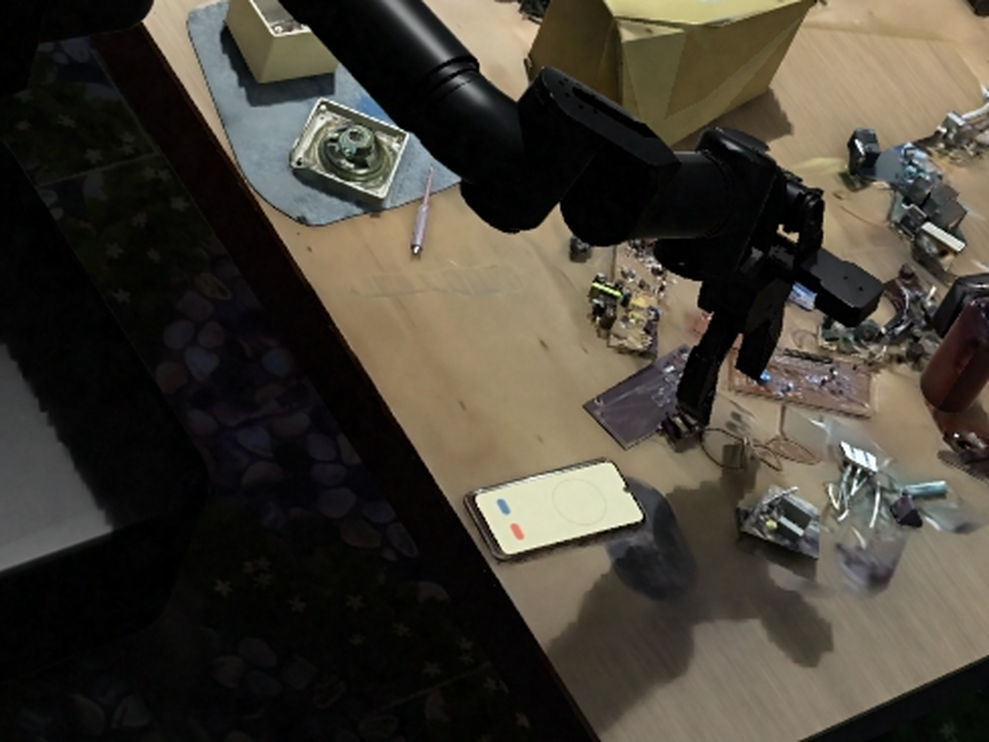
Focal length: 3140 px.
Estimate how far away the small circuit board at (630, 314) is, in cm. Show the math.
Physical size ≈ 6.9 cm
Edge pixels: (592, 308), (659, 319)
Apparent size = √((659 − 592)² + (319 − 308)²) = 68 px
Depth = focal length × physical size / apparent size = 3140 × 6.9 / 68 = 318.6 cm
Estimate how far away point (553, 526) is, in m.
2.93
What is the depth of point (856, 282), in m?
2.85
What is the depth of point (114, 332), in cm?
340.8
